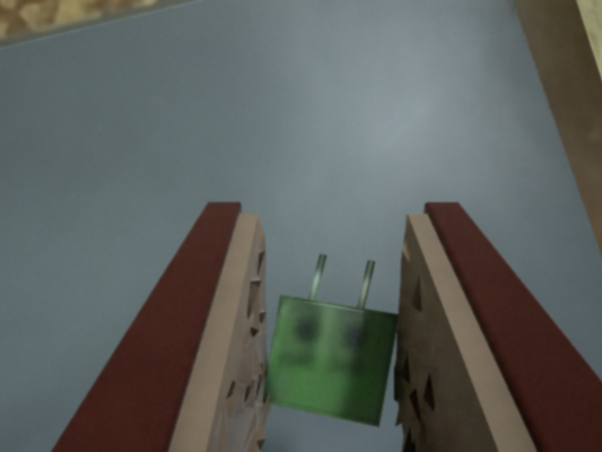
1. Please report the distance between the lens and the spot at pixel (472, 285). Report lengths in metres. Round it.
The camera is 0.05 metres from the spot at pixel (472, 285).
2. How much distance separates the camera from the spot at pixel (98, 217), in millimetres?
Around 127 millimetres.
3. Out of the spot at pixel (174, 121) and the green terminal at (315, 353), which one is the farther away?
The spot at pixel (174, 121) is more distant.
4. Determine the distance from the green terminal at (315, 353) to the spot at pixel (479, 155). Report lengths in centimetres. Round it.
About 7 centimetres, straight-line.
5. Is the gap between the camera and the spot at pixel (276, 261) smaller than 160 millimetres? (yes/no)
Yes.
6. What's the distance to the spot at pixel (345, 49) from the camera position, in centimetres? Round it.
Roughly 13 centimetres from the viewpoint.
